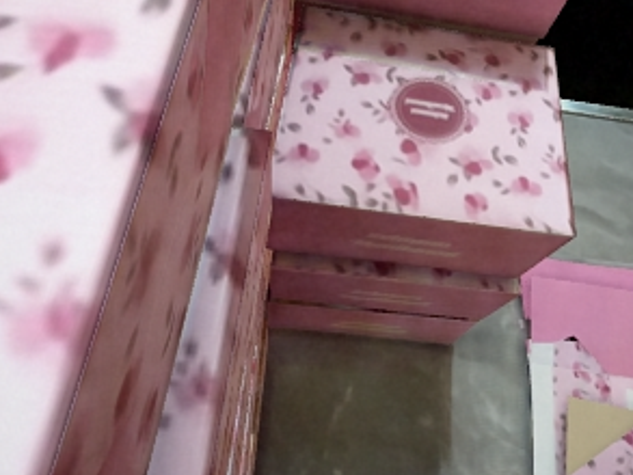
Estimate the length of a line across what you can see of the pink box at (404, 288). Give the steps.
Real size ~ 14.1 cm
Endpoints: (270, 273), (509, 300)
Size in pixels = sqrt((509 - 270)**2 + (300 - 273)**2) = 241 px
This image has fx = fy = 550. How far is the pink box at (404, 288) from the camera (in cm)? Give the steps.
Depth = focal length * real size / size in pixels = 550 * 14.1 / 241 = 32.2 cm
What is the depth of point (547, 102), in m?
0.289
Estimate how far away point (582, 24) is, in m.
0.716
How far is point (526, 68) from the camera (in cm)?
29.9
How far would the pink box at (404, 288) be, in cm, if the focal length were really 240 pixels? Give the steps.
Depth = focal length * real size / size in pixels = 240 * 14.1 / 241 = 14.0 cm
